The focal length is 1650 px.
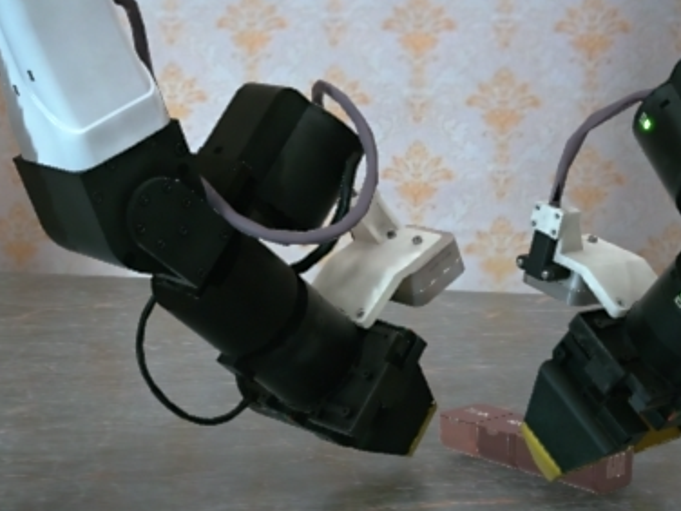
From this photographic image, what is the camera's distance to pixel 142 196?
751 mm

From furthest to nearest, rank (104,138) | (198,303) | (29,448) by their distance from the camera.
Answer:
(29,448)
(198,303)
(104,138)

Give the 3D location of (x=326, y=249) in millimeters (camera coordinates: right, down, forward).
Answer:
(-7, -3, 836)

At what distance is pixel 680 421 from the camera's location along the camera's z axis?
846mm

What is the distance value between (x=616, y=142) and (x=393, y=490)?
0.539 meters

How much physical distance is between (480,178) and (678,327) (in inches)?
22.45

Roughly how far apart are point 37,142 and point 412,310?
1.981 feet

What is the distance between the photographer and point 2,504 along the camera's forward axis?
882mm

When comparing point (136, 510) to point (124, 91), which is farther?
point (136, 510)

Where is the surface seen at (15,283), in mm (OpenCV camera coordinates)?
(-280, 24, 1423)

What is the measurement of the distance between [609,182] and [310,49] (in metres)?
0.272

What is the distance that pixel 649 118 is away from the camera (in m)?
0.856

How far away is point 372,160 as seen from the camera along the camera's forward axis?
0.805 m

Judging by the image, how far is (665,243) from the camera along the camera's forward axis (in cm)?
136.0

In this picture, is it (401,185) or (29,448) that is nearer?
(29,448)

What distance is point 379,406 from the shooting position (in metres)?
0.852

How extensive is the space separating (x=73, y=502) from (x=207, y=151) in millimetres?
207

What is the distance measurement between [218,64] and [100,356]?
0.329m

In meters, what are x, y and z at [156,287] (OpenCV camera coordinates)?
(-0.092, 0.016, 0.826)

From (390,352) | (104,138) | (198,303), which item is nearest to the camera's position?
(104,138)

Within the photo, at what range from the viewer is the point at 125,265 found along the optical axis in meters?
0.759

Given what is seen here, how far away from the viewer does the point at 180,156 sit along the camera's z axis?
2.519 ft
